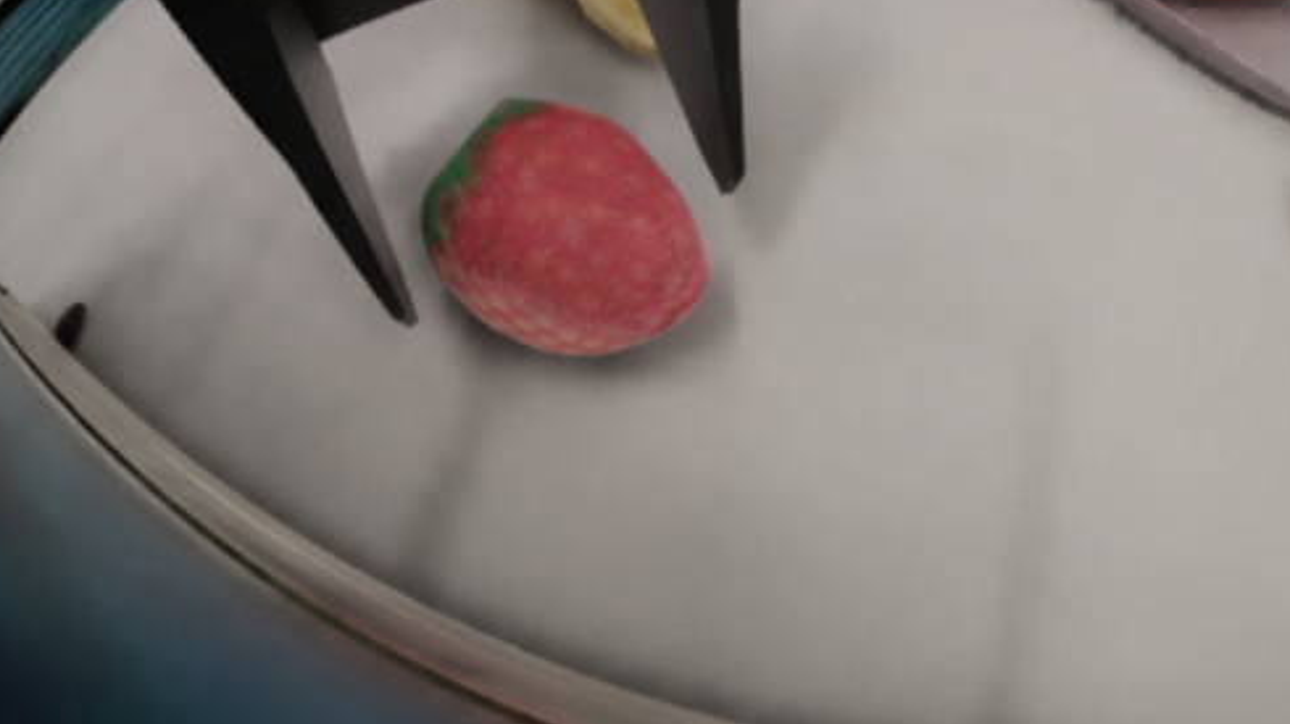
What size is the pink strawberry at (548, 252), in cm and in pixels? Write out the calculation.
True span: about 4.8 cm
Edges: (482, 319), (648, 152)
Apparent span = sqrt((648 - 482)^2 + (319 - 152)^2) = 235 px
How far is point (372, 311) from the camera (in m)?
0.14
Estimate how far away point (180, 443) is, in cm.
11.8
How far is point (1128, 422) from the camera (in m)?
0.14
